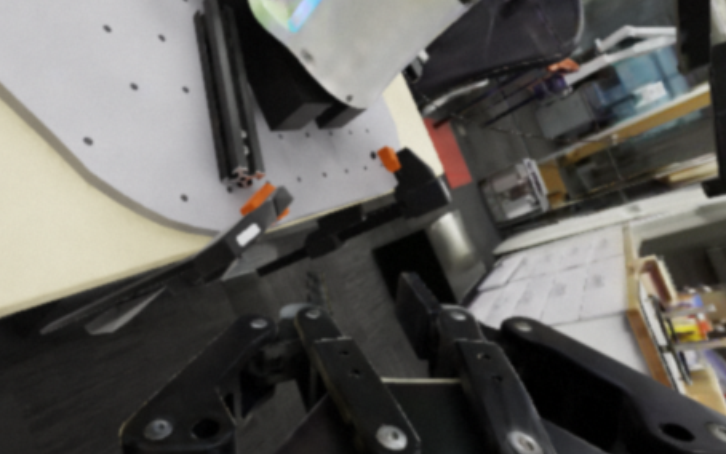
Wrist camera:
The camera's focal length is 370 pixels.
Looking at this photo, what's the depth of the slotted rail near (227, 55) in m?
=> roughly 0.298 m
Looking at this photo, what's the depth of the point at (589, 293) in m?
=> roughly 1.887 m
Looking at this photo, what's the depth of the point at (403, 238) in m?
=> roughly 1.812 m
